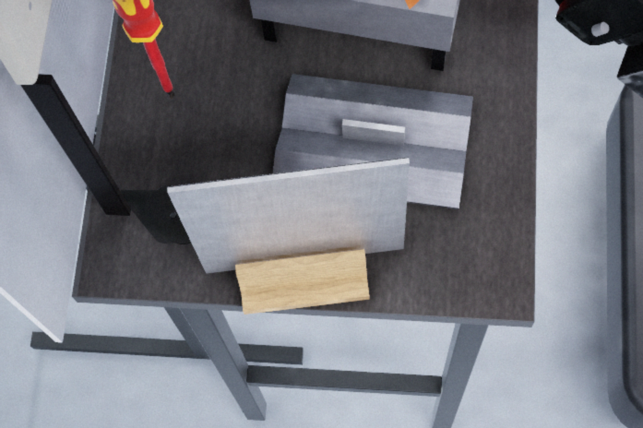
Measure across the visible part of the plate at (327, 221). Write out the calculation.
Real span ~ 17.4 cm
Opposite edges: (185, 230), (406, 202)
Span in the image = sqrt((406 - 185)**2 + (230 - 202)**2) = 223 px
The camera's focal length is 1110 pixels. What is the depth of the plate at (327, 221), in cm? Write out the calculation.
Distance from the camera = focal length * real span / span in the image = 1110 * 17.4 / 223 = 86.6 cm
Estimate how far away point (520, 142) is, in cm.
100.9
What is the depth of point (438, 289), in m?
0.967
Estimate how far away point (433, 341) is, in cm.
183.2
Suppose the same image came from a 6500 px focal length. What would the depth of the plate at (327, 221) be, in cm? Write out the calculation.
Distance from the camera = focal length * real span / span in the image = 6500 * 17.4 / 223 = 507.2 cm
